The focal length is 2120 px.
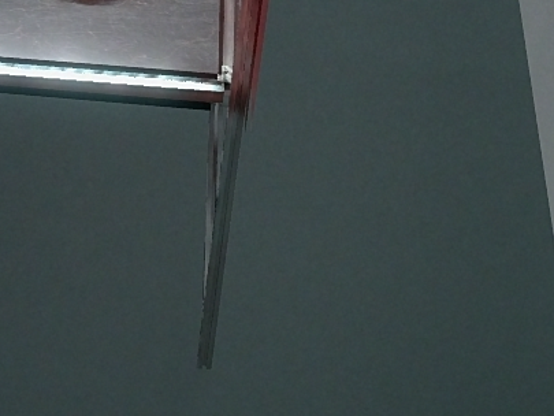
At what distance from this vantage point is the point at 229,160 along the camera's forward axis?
403.9 centimetres

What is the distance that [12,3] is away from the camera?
402.0 cm

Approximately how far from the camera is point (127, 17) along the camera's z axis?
4028 millimetres

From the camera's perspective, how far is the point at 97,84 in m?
3.903

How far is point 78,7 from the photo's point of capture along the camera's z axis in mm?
4033

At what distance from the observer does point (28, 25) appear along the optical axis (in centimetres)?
397.5

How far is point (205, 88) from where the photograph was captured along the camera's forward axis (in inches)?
154.28
